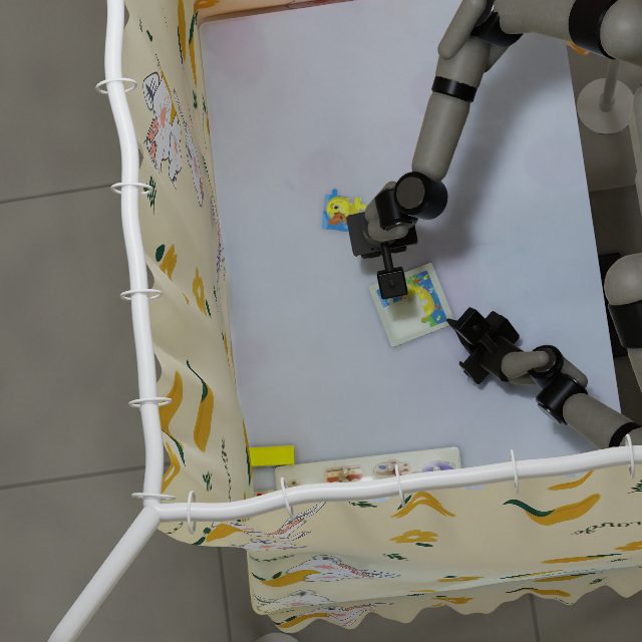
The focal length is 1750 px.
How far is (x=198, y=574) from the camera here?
137.91 inches

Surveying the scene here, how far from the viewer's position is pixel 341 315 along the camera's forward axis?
281.9 cm

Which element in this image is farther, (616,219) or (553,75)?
(616,219)

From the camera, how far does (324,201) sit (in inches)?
112.42

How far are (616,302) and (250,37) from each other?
92.3 cm

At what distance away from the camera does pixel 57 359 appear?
3.62 metres

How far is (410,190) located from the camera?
2.54m

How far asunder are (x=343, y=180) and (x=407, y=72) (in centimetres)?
20.9

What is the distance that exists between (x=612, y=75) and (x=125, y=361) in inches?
44.61

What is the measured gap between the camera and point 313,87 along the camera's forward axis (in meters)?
2.90

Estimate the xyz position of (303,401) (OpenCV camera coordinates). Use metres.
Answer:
(-0.028, 0.129, 2.798)

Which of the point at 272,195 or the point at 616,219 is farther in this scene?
the point at 616,219

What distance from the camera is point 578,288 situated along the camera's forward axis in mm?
2789

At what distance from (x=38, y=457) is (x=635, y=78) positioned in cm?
145.1

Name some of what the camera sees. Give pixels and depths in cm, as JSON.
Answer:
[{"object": "yellow block", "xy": [269, 453], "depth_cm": 277.2}, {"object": "duck puzzle board", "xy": [399, 319], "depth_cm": 280.5}]

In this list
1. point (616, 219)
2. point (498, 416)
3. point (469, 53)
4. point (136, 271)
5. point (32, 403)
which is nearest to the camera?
point (136, 271)

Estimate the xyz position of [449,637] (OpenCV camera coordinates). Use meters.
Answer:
(0.252, 0.619, 3.431)

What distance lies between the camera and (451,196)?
283.9cm
